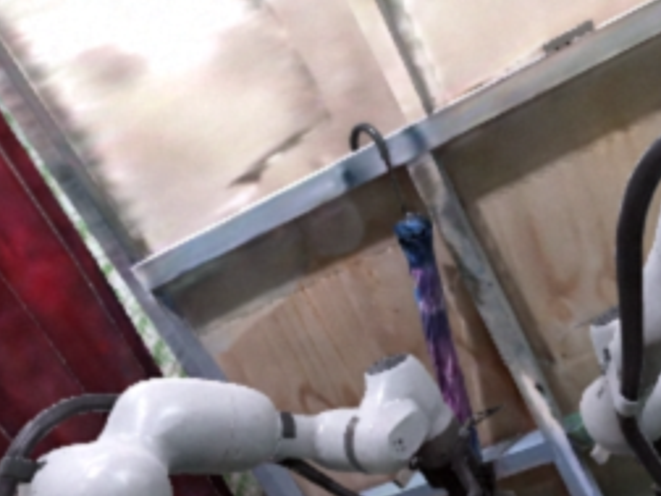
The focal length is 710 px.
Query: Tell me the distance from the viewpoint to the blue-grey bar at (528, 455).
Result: The z-distance from the camera to the blue-grey bar at (528, 455) is 4.3ft.
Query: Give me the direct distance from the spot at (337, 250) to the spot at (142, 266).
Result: Taking depth into account, the spot at (337, 250) and the spot at (142, 266) are 1.2ft apart.
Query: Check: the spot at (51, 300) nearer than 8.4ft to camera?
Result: yes
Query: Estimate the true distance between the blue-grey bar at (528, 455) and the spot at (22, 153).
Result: The distance from the blue-grey bar at (528, 455) to the spot at (22, 153) is 3.4ft.
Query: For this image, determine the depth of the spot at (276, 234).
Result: The distance between the camera and the spot at (276, 234) comes out to 4.5ft.
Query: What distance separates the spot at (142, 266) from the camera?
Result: The depth of the spot at (142, 266) is 4.5ft.
